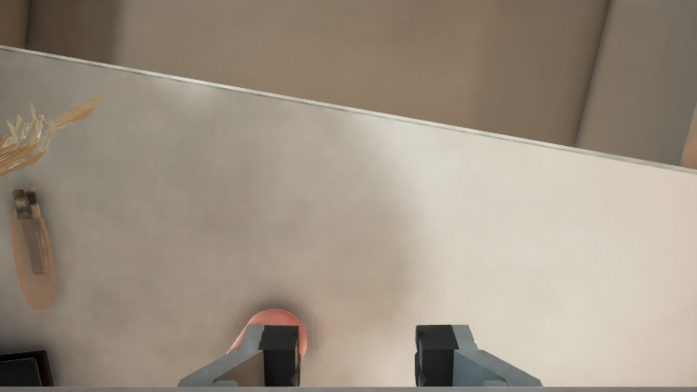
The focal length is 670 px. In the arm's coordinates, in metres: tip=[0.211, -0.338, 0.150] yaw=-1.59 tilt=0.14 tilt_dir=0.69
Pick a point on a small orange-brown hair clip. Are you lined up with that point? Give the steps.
Small orange-brown hair clip: pixel (38, 252)
Going straight down, the gripper lands at: (376, 255)
Offset right in the picture ≈ -0.153 m
Offset up in the picture ≈ -0.001 m
Picture right, in the arm's axes = (cos(yaw), sin(yaw)) = (cos(-1.59), sin(-1.59)) = (-0.019, -1.000)
Picture up, in the arm's axes = (-sin(yaw), cos(yaw)) = (1.000, -0.019)
Move = offset right × picture right + offset up × picture up = -0.153 × (-0.019, -1.000) + (-0.001) × (1.000, -0.019) = (0.002, 0.153) m
Goal = tip + move = (0.211, -0.338) + (0.002, 0.153) = (0.213, -0.185) m
Distance to move = √(0.002² + 0.153²) = 0.153 m
Lined up (within 0.02 m)? 0.153 ≥ 0.02, so no
